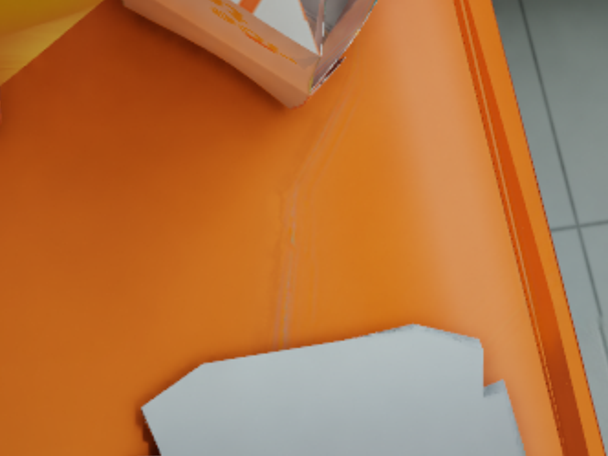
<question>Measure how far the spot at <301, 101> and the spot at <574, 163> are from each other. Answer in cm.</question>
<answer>108</answer>
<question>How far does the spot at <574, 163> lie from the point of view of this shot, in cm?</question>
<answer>174</answer>
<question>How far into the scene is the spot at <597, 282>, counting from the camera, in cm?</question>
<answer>170</answer>
